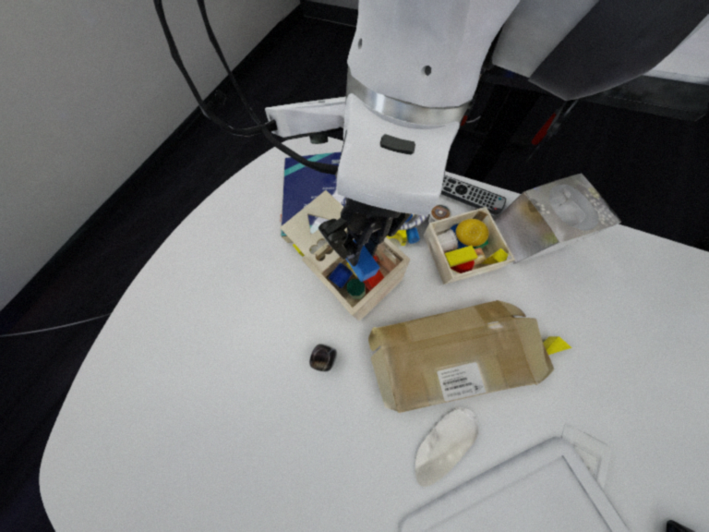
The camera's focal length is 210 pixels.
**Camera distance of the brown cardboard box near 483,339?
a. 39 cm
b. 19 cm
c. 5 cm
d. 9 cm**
a.

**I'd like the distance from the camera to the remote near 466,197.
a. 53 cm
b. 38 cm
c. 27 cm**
a.

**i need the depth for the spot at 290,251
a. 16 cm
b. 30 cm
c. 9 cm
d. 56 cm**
d.

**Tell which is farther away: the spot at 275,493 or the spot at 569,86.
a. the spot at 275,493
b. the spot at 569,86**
a.

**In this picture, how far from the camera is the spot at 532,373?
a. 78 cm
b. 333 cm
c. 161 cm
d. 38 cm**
d.

